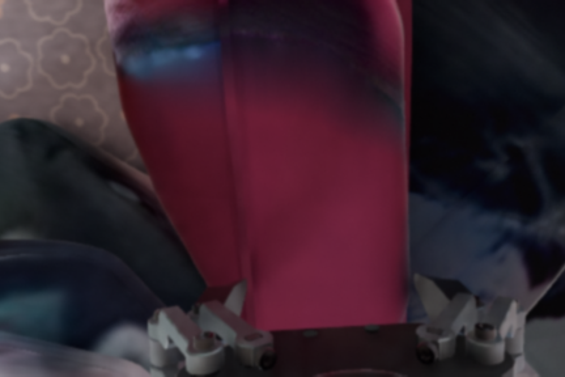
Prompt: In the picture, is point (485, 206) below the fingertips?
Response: No.

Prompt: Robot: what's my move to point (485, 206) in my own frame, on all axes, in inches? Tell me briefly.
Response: 4.3 in right, 1.2 in up and 2.5 in forward.

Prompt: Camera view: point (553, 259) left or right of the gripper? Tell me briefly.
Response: Right.

